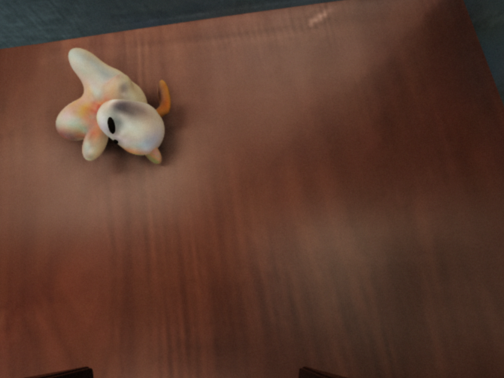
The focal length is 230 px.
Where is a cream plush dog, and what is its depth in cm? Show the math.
Location: (89, 121)
Opposite edges: (72, 102), (162, 119)
Size in the image = √((162 − 72)² + (119 − 102)²) = 92 px
Actual size ≈ 5.1 cm
Depth = focal length × actual size ÷ size in the image = 230 × 5.1 ÷ 92 = 12.8 cm
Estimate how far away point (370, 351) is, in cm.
12.5
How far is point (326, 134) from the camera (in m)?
0.146
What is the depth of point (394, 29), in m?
0.158
